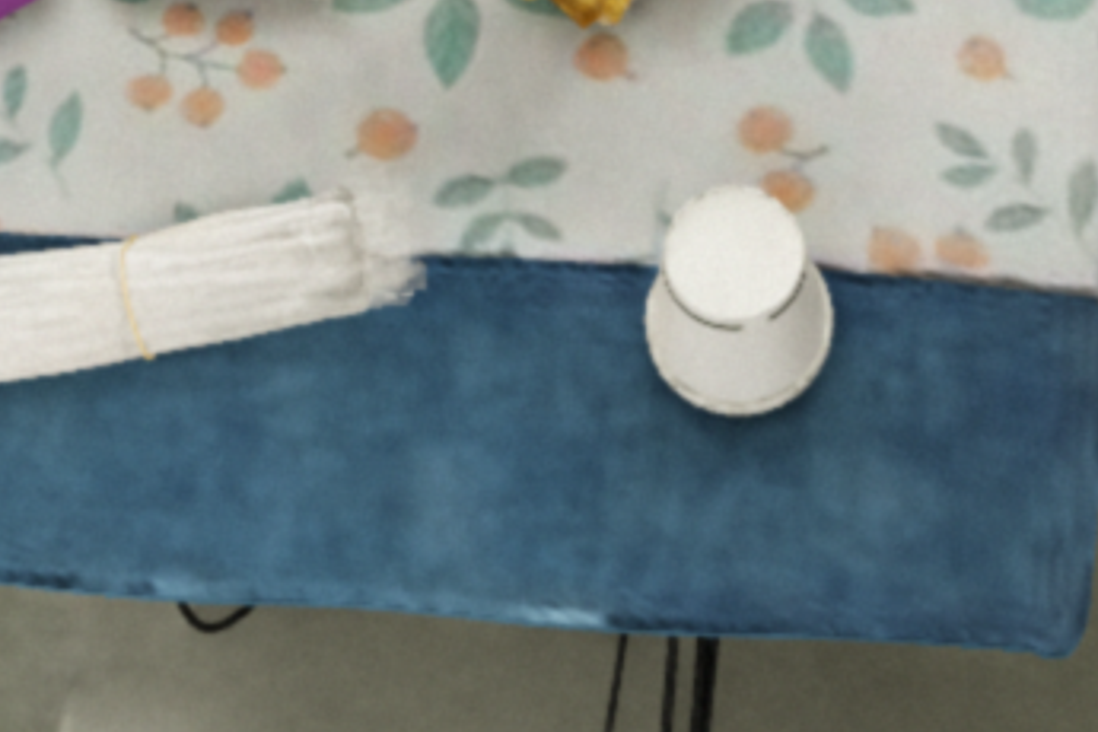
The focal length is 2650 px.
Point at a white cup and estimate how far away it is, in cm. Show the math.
Pixel: (720, 326)
Edges: (646, 300), (829, 300)
Apparent span = 829 − 646 = 183 px
Actual span ≈ 7.4 cm
Depth = focal length × actual span / apparent span = 2650 × 7.4 / 183 = 107.2 cm
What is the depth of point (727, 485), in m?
1.069
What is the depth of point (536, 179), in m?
1.111
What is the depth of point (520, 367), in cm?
108.6
